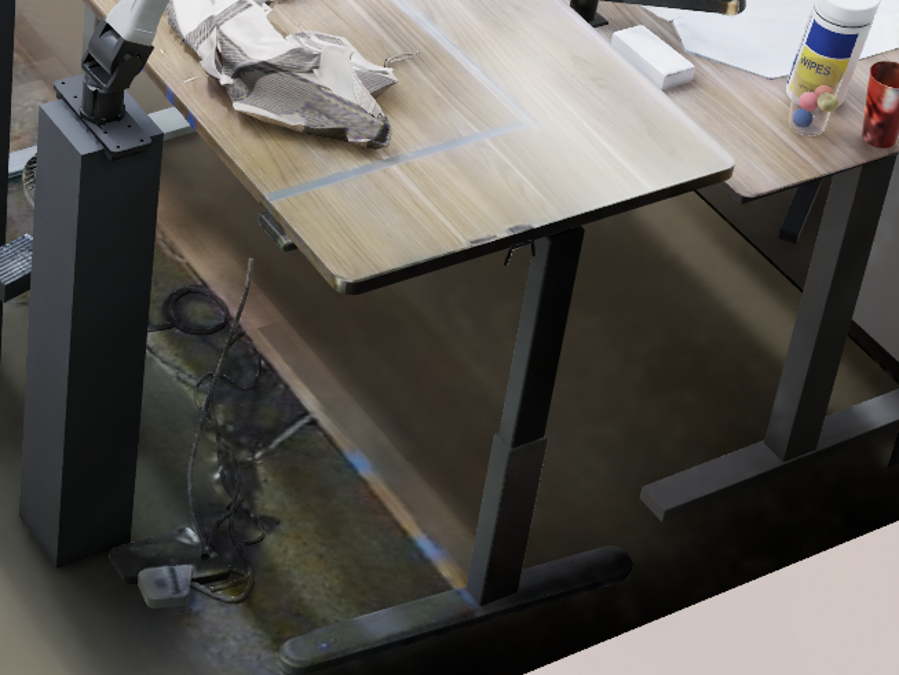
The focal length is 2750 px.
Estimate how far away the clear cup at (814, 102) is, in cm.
452.5
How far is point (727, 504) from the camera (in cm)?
499.7
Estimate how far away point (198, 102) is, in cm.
427.3
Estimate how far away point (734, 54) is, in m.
4.711
